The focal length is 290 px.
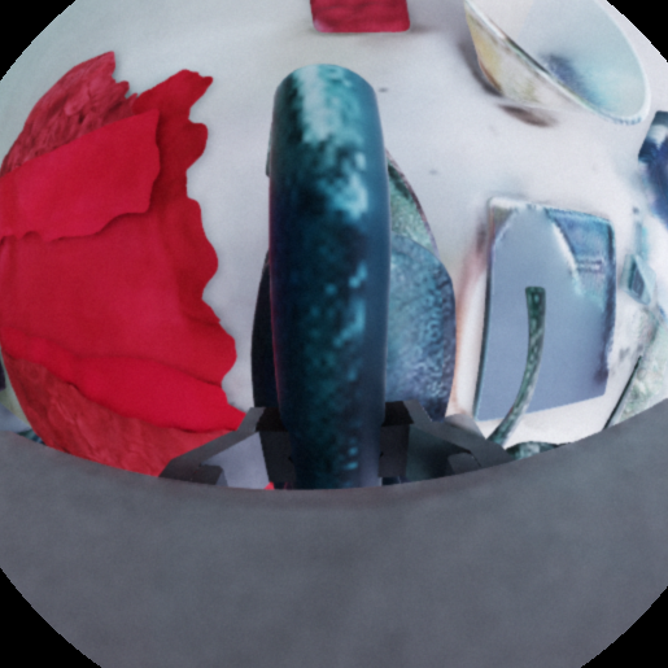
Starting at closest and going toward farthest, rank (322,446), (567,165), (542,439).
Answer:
(322,446) → (567,165) → (542,439)

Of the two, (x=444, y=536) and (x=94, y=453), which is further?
(x=94, y=453)

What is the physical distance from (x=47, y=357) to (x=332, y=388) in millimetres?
423

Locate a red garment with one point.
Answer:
(108, 359)

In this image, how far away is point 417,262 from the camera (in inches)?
4.72

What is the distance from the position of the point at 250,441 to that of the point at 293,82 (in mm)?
91

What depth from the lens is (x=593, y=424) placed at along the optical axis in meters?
0.269

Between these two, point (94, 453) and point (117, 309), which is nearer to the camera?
point (117, 309)

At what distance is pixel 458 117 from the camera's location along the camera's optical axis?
18.4 cm

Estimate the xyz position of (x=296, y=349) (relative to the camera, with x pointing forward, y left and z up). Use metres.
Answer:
(0.062, 0.008, -0.003)

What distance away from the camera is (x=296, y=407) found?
66 millimetres

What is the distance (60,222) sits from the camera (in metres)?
0.200

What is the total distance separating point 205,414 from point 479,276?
28.3 centimetres

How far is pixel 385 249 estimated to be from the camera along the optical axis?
0.060 metres

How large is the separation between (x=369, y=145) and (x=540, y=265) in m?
0.237

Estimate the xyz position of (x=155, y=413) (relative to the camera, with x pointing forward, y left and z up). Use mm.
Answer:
(258, 189, -85)

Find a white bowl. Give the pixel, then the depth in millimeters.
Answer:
(520, 61), 96 millimeters

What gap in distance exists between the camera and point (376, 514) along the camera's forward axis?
31 mm

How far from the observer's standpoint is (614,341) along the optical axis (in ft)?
0.776
